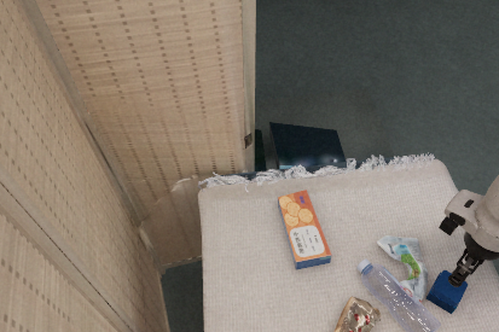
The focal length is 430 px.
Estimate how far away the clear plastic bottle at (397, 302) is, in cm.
99.8
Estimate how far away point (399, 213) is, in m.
1.190
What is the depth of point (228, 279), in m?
1.084
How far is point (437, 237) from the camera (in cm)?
114.0
